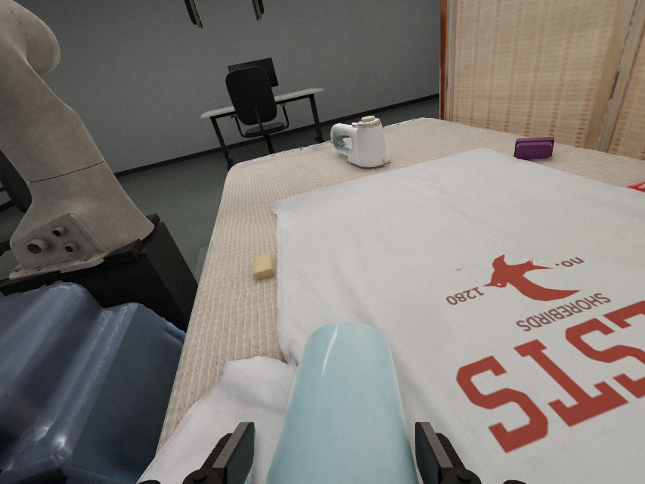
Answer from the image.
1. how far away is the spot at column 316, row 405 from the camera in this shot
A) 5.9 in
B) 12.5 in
A
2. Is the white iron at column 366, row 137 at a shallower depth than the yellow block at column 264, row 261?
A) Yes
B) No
B
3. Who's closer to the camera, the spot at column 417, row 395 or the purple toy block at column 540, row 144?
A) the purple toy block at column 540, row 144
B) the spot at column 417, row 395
B
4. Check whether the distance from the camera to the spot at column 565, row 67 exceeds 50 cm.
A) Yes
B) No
A
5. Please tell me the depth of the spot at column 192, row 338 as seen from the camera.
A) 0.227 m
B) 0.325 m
B
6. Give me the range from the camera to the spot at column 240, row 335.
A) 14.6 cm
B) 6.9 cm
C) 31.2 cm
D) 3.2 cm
C
